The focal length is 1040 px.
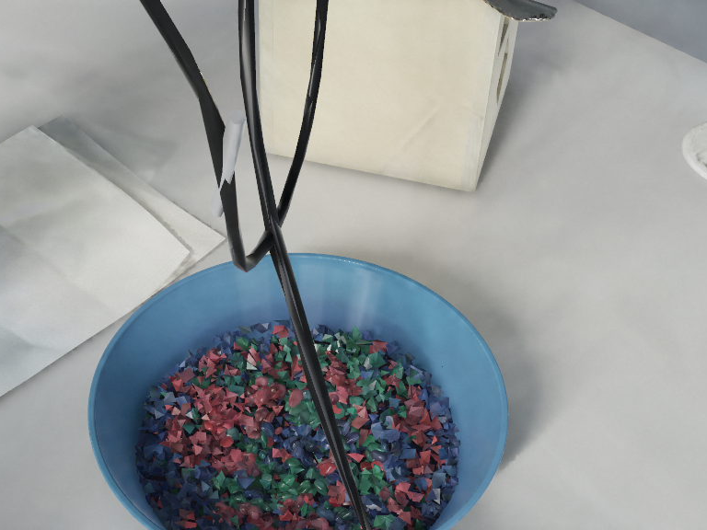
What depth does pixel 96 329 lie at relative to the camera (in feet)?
1.80

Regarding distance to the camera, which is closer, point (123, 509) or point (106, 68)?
point (123, 509)

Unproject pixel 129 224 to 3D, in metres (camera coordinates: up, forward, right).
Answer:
(0.023, 0.607, -0.131)

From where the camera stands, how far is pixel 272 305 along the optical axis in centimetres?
50.8

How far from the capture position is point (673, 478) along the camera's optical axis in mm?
497

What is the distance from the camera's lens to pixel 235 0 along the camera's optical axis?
82.3cm

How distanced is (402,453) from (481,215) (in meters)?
0.22

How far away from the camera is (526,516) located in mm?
477

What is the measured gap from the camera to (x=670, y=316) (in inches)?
22.75

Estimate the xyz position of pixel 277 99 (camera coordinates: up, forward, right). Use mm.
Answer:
(102, 644, -47)

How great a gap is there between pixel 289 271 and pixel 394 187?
0.29 m

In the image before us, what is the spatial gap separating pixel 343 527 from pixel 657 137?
15.50 inches

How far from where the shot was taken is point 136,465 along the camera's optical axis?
0.44 metres

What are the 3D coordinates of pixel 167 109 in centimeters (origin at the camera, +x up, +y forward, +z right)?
(10.6, 70.8, -12.7)

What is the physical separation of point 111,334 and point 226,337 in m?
0.08

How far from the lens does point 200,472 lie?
1.445 feet

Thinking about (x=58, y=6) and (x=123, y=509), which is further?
(x=58, y=6)

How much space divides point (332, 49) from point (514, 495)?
278 millimetres

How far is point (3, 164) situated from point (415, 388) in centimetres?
31.7

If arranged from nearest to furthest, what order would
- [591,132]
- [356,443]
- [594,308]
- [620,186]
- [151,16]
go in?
[151,16] < [356,443] < [594,308] < [620,186] < [591,132]

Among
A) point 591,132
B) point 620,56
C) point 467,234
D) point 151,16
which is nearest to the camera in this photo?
point 151,16

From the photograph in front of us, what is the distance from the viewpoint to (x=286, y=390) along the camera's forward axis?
1.605ft
